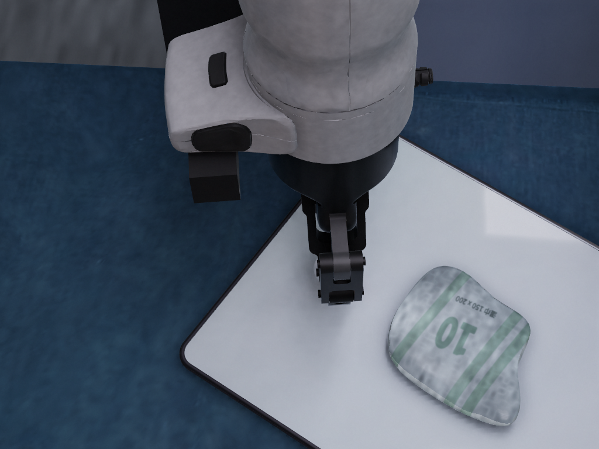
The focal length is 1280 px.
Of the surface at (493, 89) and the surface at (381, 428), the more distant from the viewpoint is the surface at (493, 89).
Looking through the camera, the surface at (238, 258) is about 86.3 cm away.
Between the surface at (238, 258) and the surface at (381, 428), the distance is 15.6 cm.
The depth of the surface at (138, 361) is 82.6 cm.
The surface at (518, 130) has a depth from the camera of 91.2 cm.
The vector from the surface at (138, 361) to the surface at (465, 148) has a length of 27.5 cm.
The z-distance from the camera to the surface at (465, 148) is 90.5 cm.
